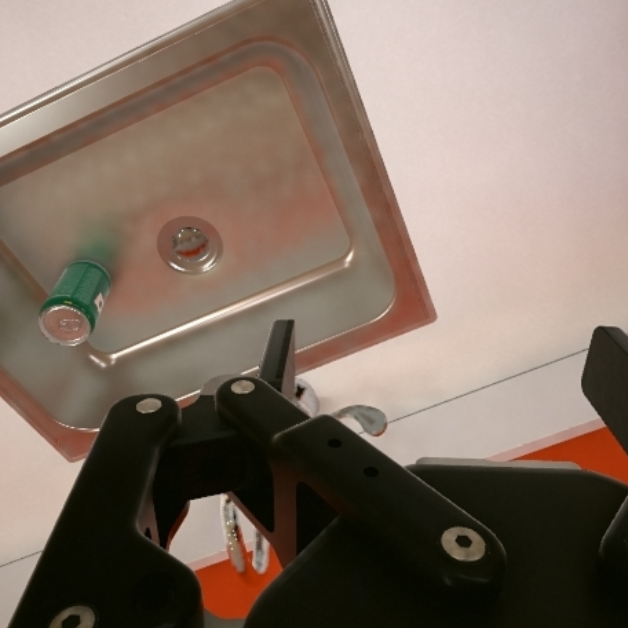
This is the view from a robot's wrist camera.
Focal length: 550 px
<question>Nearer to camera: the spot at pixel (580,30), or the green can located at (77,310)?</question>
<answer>the spot at pixel (580,30)</answer>
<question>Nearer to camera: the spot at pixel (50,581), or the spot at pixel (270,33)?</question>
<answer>the spot at pixel (50,581)</answer>
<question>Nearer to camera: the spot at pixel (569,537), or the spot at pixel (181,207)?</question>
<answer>the spot at pixel (569,537)</answer>
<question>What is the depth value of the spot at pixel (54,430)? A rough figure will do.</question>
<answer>0.65 m</answer>
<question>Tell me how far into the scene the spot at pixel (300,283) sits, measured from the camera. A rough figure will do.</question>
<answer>0.69 m</answer>
